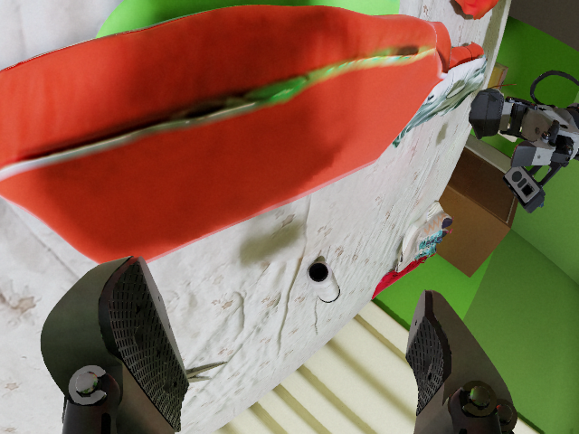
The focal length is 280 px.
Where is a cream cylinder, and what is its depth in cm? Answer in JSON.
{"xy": [323, 271], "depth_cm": 43.0}
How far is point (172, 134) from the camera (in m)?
0.089
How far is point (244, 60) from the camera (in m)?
0.098
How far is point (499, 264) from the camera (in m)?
1.503
